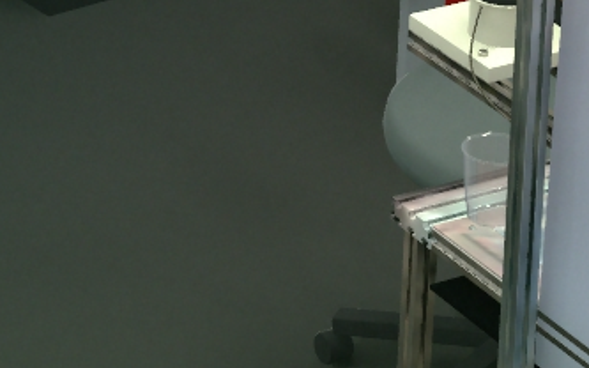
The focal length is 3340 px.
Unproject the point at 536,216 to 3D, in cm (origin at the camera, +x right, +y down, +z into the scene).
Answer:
(26.6, 3.6, 368.3)

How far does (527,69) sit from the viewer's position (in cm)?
359.5

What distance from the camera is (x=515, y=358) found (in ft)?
12.31

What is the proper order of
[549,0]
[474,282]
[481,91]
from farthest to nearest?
[481,91] → [474,282] → [549,0]

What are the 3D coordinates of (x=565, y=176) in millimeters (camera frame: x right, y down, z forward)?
(294, -9, 3642)

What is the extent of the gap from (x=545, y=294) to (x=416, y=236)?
0.862 ft

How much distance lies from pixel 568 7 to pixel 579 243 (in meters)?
0.27

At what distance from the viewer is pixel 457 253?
12.702ft

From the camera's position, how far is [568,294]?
145.17 inches

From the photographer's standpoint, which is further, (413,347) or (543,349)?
(413,347)

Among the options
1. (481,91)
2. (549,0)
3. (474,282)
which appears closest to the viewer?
(549,0)

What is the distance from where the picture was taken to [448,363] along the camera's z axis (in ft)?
16.84

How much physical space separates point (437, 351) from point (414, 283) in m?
1.20

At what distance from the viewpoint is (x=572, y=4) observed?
140.11 inches

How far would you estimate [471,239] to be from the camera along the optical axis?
3879 millimetres

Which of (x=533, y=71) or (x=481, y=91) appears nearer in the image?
(x=533, y=71)

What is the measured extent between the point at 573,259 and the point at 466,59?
2.003ft

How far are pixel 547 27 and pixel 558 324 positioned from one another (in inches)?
13.84

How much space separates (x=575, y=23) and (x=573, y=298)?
31.9 centimetres

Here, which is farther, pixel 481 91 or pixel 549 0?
pixel 481 91

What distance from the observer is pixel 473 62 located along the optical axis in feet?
13.79

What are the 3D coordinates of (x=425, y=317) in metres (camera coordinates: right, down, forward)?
(0.157, 0.160, 4.013)

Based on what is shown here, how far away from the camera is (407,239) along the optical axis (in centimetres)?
396.6
